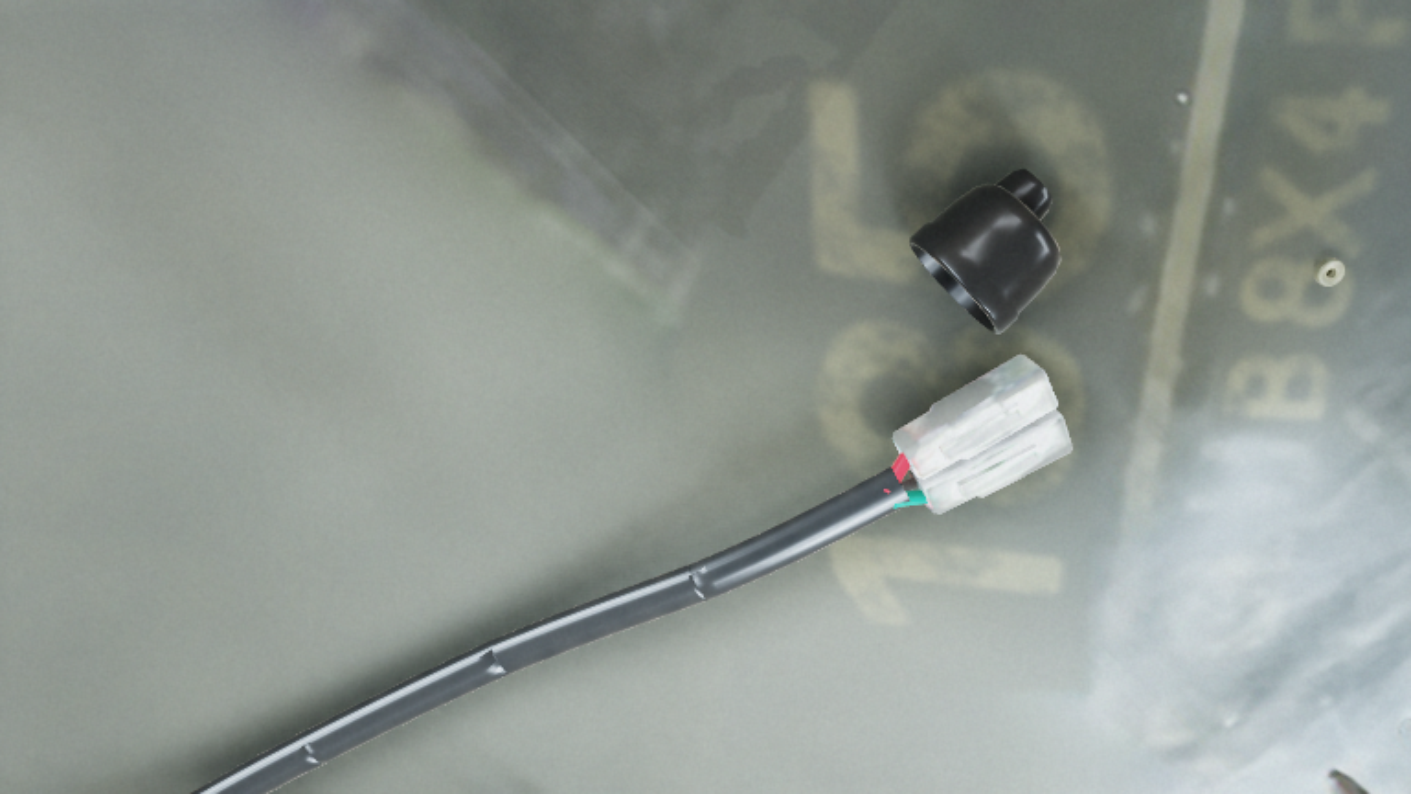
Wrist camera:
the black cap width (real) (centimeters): 2
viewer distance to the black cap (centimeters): 17
